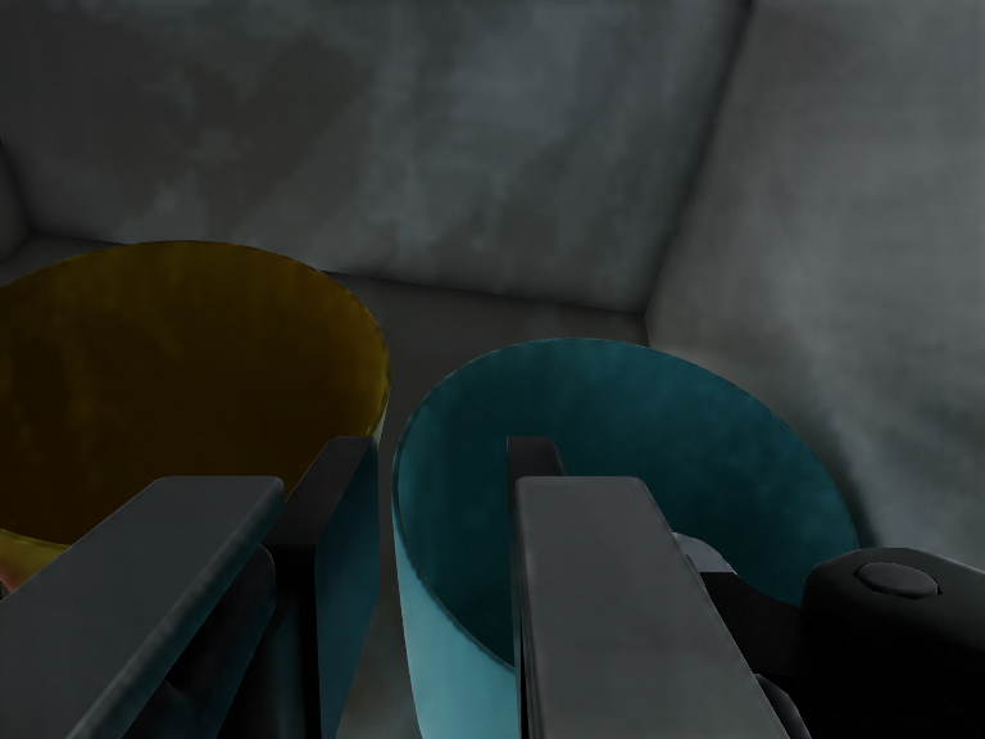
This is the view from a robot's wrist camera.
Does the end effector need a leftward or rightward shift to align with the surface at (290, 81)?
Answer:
left
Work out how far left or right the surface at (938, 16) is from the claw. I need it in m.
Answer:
0.083 metres to the right
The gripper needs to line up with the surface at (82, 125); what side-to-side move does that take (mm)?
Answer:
132 millimetres to the left
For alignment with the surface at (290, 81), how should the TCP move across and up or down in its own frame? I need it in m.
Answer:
0.058 metres to the left and 0.082 metres up
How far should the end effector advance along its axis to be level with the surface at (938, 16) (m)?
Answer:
0.042 metres
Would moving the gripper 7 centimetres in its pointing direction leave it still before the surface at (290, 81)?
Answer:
yes
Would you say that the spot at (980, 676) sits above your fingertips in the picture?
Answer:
no
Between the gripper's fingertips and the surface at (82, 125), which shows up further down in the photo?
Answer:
the gripper's fingertips
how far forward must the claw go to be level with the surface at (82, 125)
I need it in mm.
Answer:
177 millimetres
